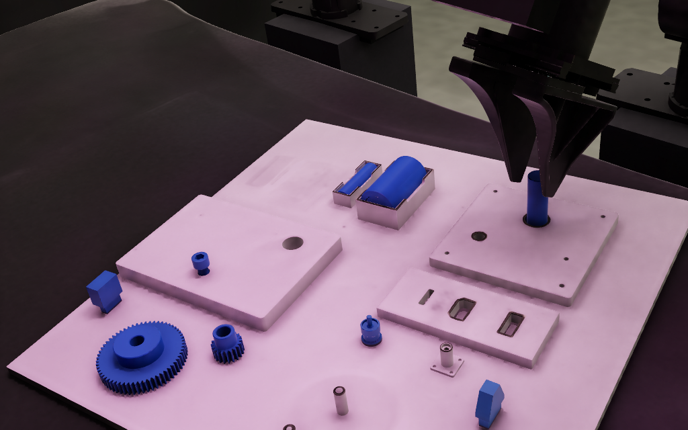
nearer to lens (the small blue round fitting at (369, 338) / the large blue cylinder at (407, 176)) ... the small blue round fitting
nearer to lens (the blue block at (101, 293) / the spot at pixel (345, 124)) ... the blue block at (101, 293)
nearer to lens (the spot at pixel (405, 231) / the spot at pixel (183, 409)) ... the spot at pixel (183, 409)
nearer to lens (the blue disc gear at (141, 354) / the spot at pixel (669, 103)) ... the blue disc gear at (141, 354)
